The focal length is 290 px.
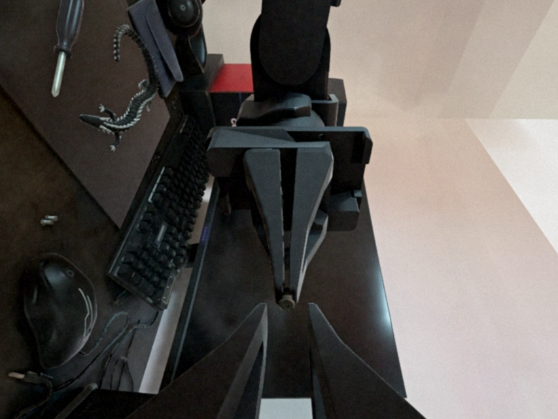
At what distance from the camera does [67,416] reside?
322 millimetres

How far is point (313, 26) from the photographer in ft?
0.64

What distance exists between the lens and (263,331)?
10.9 cm

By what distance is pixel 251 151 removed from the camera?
161 mm

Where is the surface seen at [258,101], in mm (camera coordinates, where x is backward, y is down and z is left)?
(-232, -83, 15)

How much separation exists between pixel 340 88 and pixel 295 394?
0.71m

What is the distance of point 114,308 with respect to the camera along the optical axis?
0.44 metres

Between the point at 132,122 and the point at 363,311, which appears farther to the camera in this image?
the point at 132,122

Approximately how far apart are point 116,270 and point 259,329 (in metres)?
0.40

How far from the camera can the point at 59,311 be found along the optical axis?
30.1cm

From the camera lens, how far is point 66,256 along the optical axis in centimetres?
35.4

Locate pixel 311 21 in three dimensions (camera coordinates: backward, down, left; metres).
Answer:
(-0.193, -0.121, -0.022)

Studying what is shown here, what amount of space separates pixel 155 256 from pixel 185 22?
439 millimetres

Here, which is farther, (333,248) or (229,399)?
(333,248)

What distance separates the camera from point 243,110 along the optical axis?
21.3cm

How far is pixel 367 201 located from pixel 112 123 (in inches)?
17.13

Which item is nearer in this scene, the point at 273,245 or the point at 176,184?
the point at 273,245
